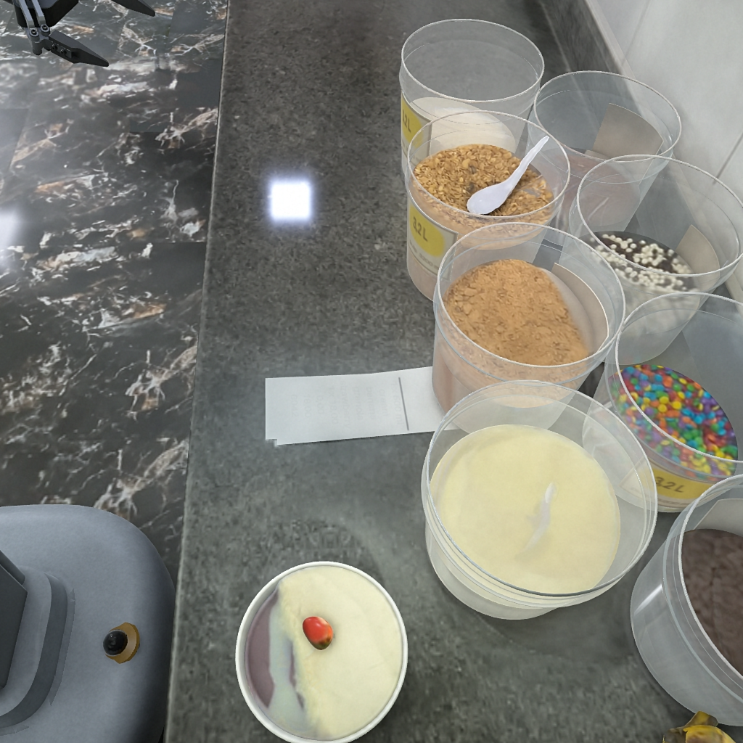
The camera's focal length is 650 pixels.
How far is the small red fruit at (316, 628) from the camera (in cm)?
50.1
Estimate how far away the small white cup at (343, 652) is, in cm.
51.8
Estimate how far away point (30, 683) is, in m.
1.025
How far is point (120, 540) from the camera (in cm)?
123.7
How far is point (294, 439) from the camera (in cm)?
69.2
